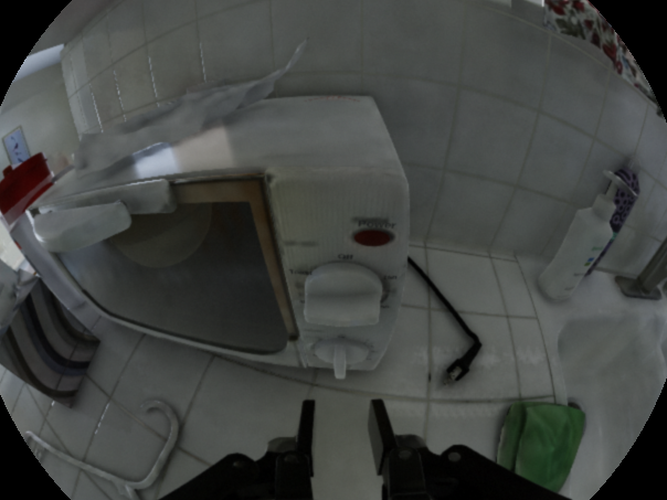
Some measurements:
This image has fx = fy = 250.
> The striped package at pixel (73,349) is less than 7 centimetres from camera, true? Write 1 for yes and 0 for no.
0
> Estimate the extra distance from the camera to the white napkin at pixel (149,128) compared with pixel (98,215). I need it in centimeters.
4.9 centimetres
> Which of the plastic clothes hanger at pixel (169,448) and the white soap bottle at pixel (576,252) is at the greater distance from the camera?
the white soap bottle
> Checking: how far is the white toaster oven at pixel (168,252) from my camera right now (centimeters)?
12.2 centimetres
> From where the camera stands, is pixel (321,336) or pixel (325,169) closer?
pixel (325,169)
> What depth does the camera see pixel (303,288) at (centimeters)?
12.9 centimetres
> Find the distance between pixel (130,123) and the camera. I need it in centimeters.
13.3 centimetres
